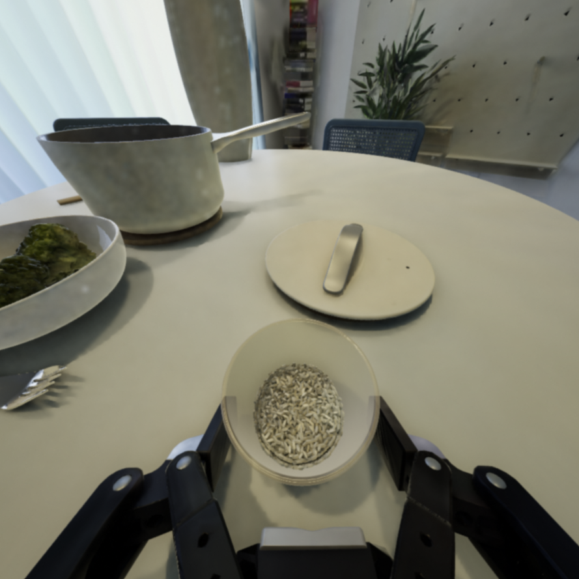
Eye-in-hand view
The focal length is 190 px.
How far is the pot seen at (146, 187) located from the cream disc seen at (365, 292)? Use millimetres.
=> Approx. 281 mm
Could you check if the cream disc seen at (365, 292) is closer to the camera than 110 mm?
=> No
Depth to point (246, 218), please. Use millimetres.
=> Approx. 360 mm
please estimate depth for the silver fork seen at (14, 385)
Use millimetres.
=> Approx. 147 mm
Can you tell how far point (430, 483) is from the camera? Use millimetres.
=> Approx. 65 mm
